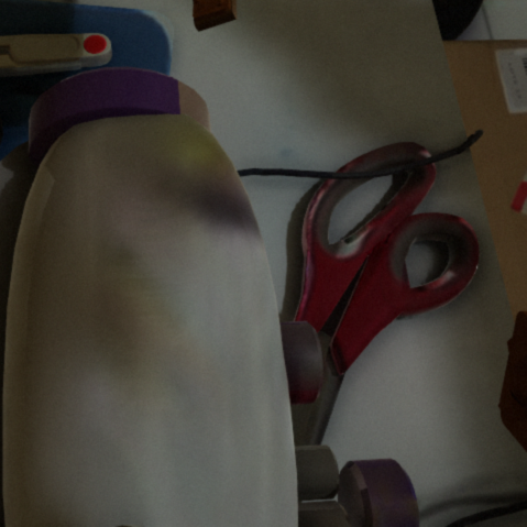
sensor-to-white thread snips distance: 382 mm.
end effector approach distance the dark grey cord at (428, 160): 284 mm.
the black cable at (495, 514) ahead of fingertips along the tool axis: 177 mm.
the dark grey cord at (428, 160) horizontal side vs hand: Right.
Up/down (gripper camera) from the gripper's centerline to the black cable at (495, 514): Down.
